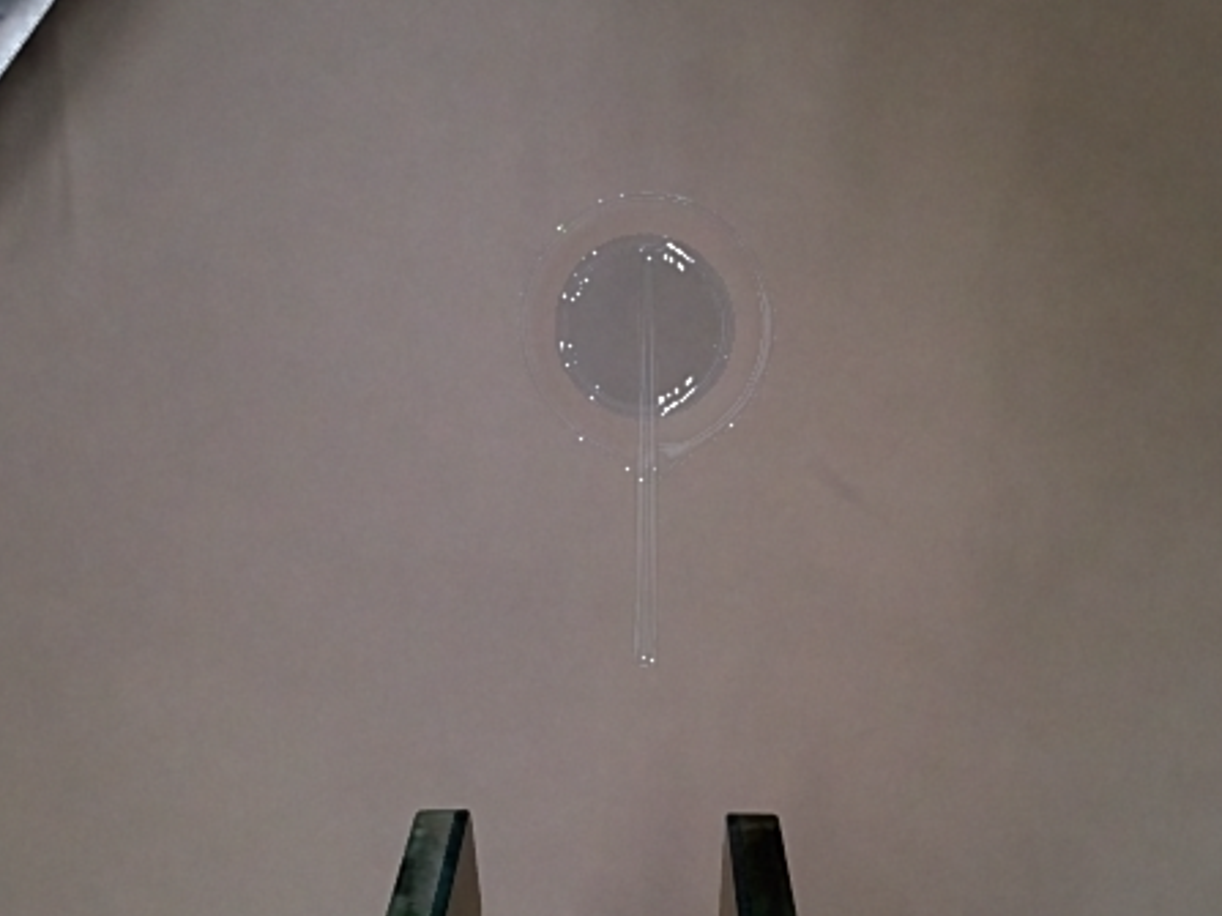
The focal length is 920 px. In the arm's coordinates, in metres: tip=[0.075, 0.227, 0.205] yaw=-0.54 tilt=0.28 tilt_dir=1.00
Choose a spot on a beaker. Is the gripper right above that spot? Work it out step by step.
Beaker: at (591, 274)
Going straight down, the gripper lands at: (618, 561)
Error right in the image ≈ -0.006 m
Error up in the image ≈ 0.086 m
Image right, in the arm's axes = (cos(yaw), sin(yaw)) = (cos(-0.54), sin(-0.54)) = (0.858, -0.514)
Image up, in the arm's axes = (-sin(yaw), cos(yaw)) = (0.514, 0.858)
Move = error right × image right + error up × image up = -0.006 × (0.858, -0.514) + 0.086 × (0.514, 0.858) = (0.039, 0.077) m
Goal = tip + move = (0.075, 0.227) + (0.039, 0.077) = (0.114, 0.304) m
Distance to move = √(0.039² + 0.077²) = 0.086 m
Lined up (within 0.02 m)? 0.086 ≥ 0.02, so no
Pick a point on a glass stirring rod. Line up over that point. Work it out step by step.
Glass stirring rod: at (646, 419)
Going straight down, the gripper lands at: (618, 561)
Error right in the image ≈ 0.008 m
Error up in the image ≈ 0.051 m
Image right, in the arm's axes = (cos(yaw), sin(yaw)) = (cos(-0.54), sin(-0.54)) = (0.858, -0.514)
Image up, in the arm's axes = (-sin(yaw), cos(yaw)) = (0.514, 0.858)
Move = error right × image right + error up × image up = 0.008 × (0.858, -0.514) + 0.051 × (0.514, 0.858) = (0.033, 0.040) m
Goal = tip + move = (0.075, 0.227) + (0.033, 0.040) = (0.108, 0.267) m
Distance to move = √(0.033² + 0.040²) = 0.052 m
Lined up before moving (within 0.02 m)? 0.052 ≥ 0.02, so no
